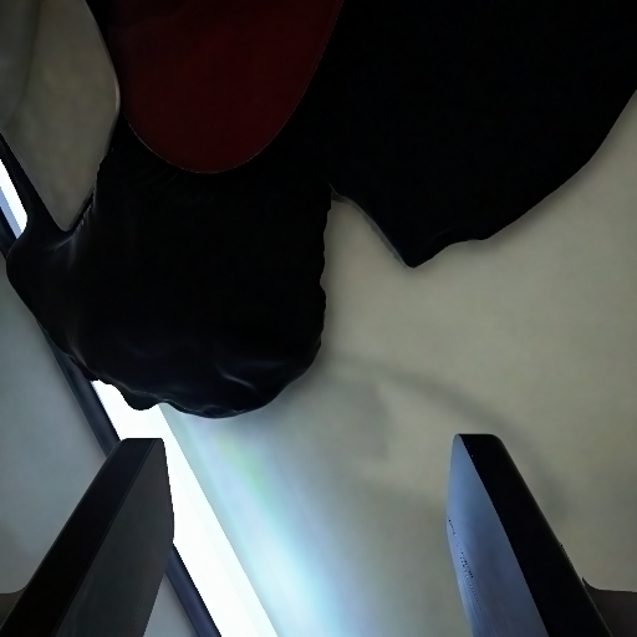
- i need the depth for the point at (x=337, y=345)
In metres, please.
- 0.266 m
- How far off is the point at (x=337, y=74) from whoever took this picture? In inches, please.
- 7.5 in
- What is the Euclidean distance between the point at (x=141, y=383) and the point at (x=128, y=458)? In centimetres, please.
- 23.0 cm
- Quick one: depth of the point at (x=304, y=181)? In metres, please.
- 0.225 m
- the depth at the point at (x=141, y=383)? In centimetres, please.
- 28.6 cm
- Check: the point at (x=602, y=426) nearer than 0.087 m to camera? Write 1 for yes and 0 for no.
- 0
